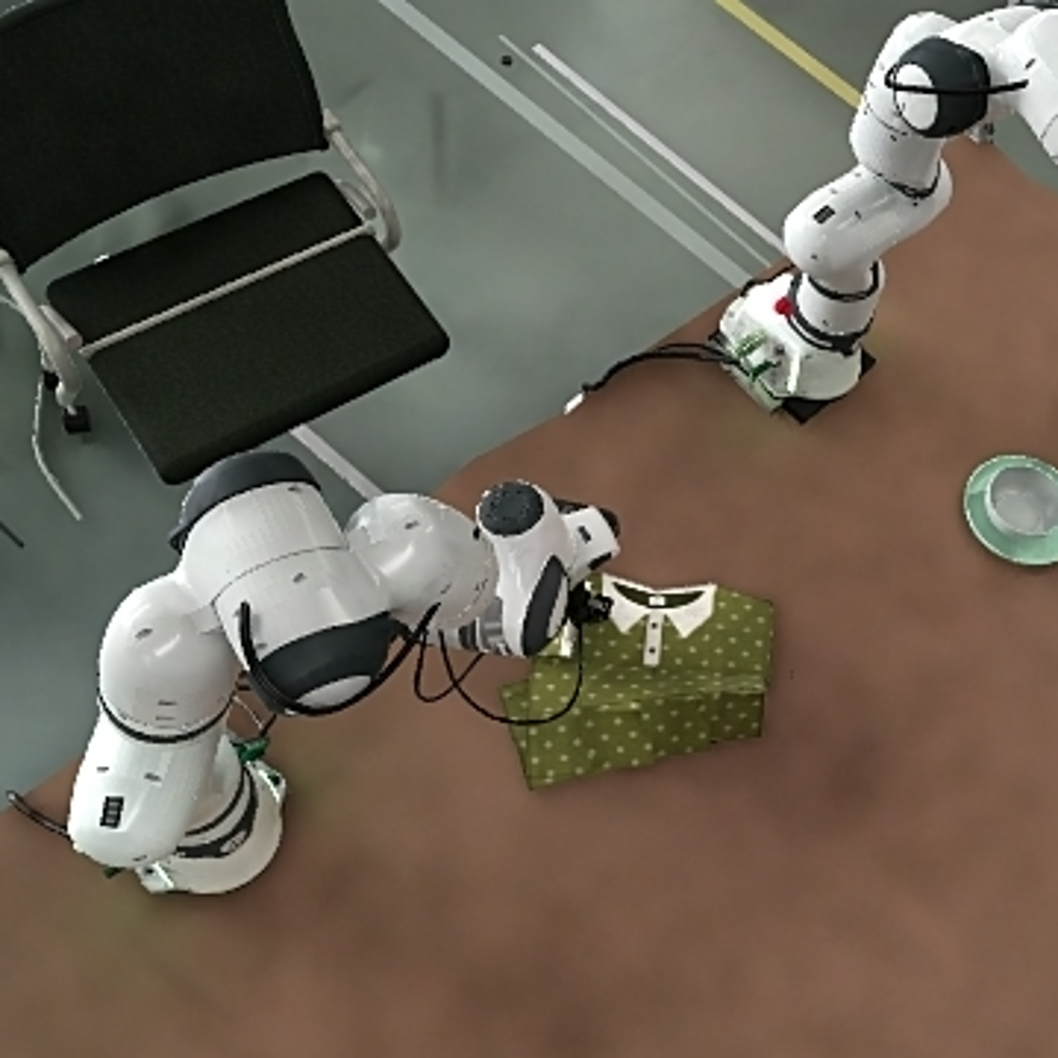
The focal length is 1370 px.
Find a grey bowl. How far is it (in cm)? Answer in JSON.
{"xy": [1033, 501], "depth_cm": 203.4}
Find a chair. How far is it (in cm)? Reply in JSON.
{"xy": [95, 133], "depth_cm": 216.8}
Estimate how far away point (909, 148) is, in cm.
160.7
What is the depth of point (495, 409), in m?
2.817
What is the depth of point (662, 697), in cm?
173.6
